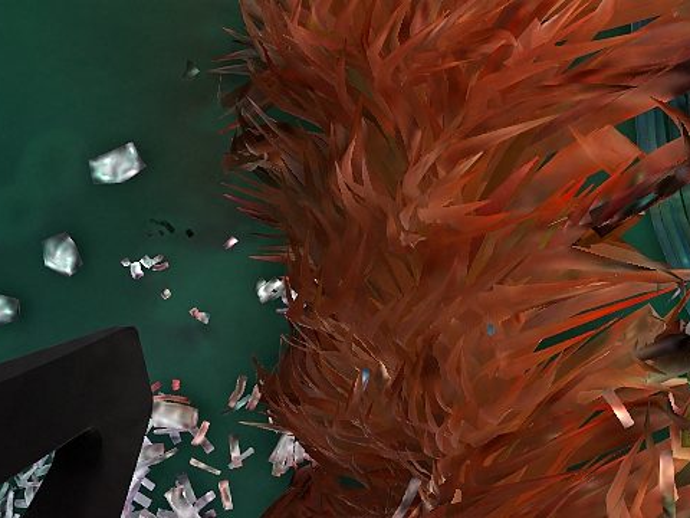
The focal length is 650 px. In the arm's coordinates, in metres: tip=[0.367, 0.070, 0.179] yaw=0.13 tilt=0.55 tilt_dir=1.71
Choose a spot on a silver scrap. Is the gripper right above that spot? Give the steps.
Silver scrap: at (59, 246)
Where the gripper would land: (438, 337)
Error right in the image ≈ -0.134 m
Error up in the image ≈ 0.030 m
Image right, in the arm's axes = (cos(yaw), sin(yaw)) = (cos(0.13), sin(0.13)) = (0.992, 0.130)
Image up, in the arm's axes = (-sin(yaw), cos(yaw)) = (-0.130, 0.992)
Move = error right * image right + error up * image up = -0.134 * (0.992, 0.130) + 0.030 * (-0.130, 0.992) = (-0.137, 0.012) m
Target = tip + move = (0.367, 0.070) + (-0.137, 0.012) = (0.230, 0.082) m
Distance to move = sqrt((-0.137)^2 + 0.012^2) = 0.138 m
Lined up (within 0.02 m)? 0.138 >= 0.02, so no
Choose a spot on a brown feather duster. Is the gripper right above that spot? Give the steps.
Brown feather duster: at (436, 107)
Where the gripper would land: (438, 337)
Error right in the image ≈ 0.000 m
Error up in the image ≈ 0.066 m
Image right, in the arm's axes = (cos(yaw), sin(yaw)) = (cos(0.13), sin(0.13)) = (0.992, 0.130)
Image up, in the arm's axes = (-sin(yaw), cos(yaw)) = (-0.130, 0.992)
Move = error right * image right + error up * image up = 0.000 * (0.992, 0.130) + 0.066 * (-0.130, 0.992) = (-0.009, 0.065) m
Target = tip + move = (0.367, 0.070) + (-0.009, 0.065) = (0.358, 0.135) m
Distance to move = sqrt((-0.009)^2 + 0.065^2) = 0.066 m
Lined up (within 0.02 m)? 0.066 >= 0.02, so no
